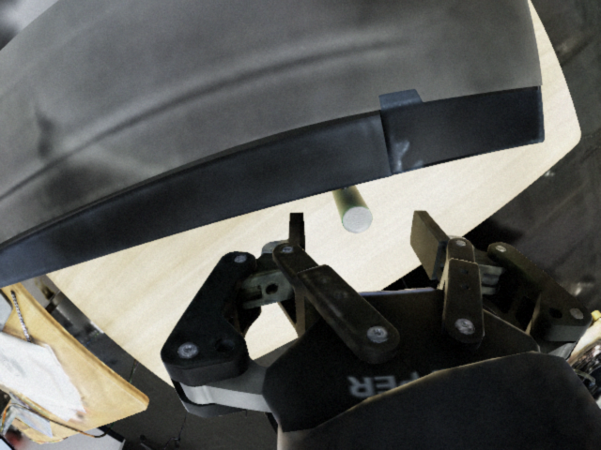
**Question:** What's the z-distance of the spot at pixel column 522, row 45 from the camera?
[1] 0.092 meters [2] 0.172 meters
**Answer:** [1] 0.092 meters

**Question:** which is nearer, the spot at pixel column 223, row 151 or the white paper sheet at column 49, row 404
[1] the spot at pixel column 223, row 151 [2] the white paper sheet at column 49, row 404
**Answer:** [1] the spot at pixel column 223, row 151

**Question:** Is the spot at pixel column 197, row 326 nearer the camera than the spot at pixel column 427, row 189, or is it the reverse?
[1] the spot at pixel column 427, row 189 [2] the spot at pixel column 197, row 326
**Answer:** [2] the spot at pixel column 197, row 326

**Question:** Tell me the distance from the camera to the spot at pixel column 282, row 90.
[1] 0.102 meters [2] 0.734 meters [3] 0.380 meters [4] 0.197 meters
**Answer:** [1] 0.102 meters

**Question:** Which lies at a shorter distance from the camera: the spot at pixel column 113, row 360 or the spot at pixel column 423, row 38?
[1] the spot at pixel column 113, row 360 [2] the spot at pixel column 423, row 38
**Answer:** [2] the spot at pixel column 423, row 38

